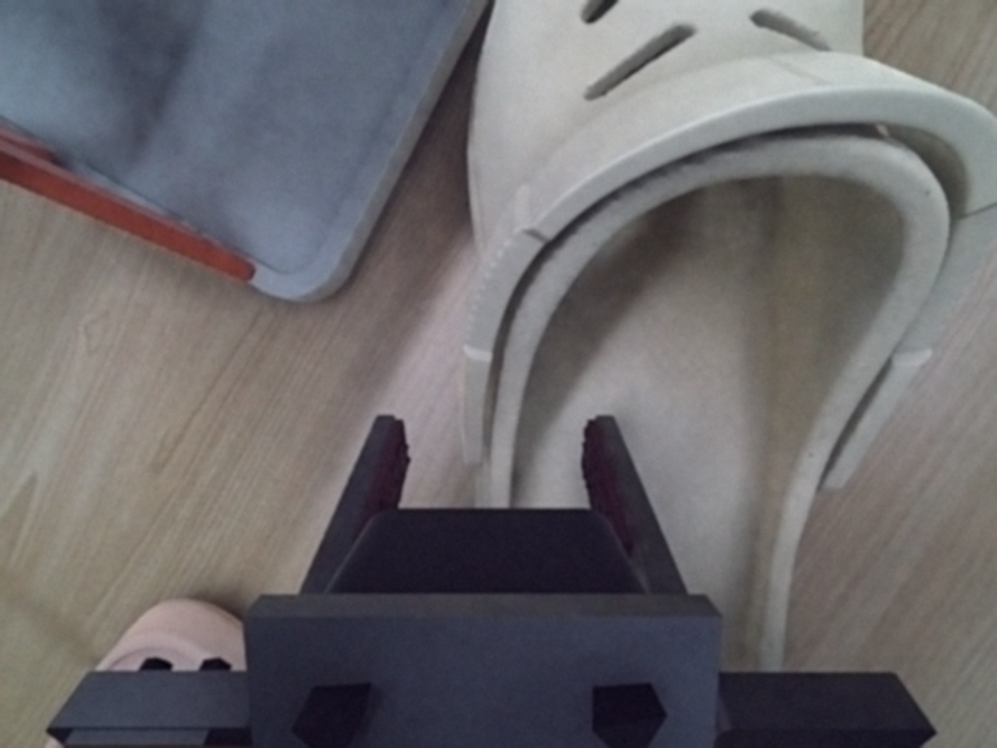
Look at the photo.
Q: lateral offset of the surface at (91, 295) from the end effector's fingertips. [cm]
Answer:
left: 18.6
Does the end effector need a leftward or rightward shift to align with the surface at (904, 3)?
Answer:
right
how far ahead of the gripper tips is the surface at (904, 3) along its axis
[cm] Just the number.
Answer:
10.1
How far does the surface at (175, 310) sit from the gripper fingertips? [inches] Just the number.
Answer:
6.5
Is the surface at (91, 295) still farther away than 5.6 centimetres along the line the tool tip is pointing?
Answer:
yes
